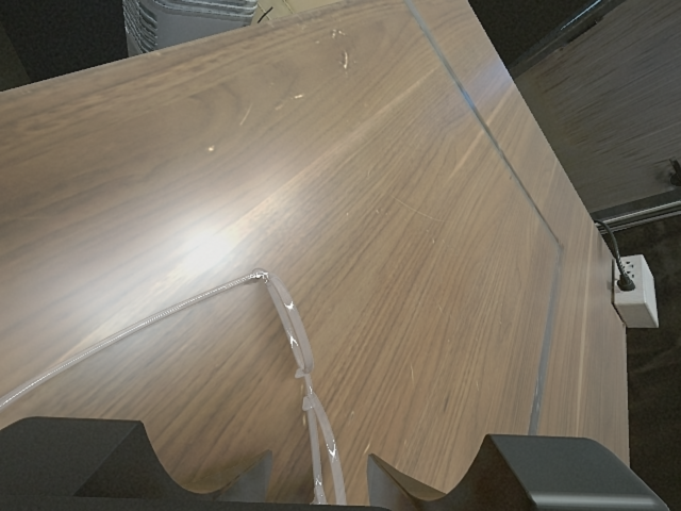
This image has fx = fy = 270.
- What distance separates the clear glasses at x=322, y=470 from the camera?
A. 30 cm
B. 4 cm
C. 8 cm
D. 15 cm
- D
- how much farther is the white power strip box at x=637, y=283 compared to point x=462, y=402
A. 29 cm
B. 17 cm
C. 48 cm
- A
- In this photo, does point x=283, y=384 lie less than 10 cm from the point the shot was taken from?
A. Yes
B. No
- B
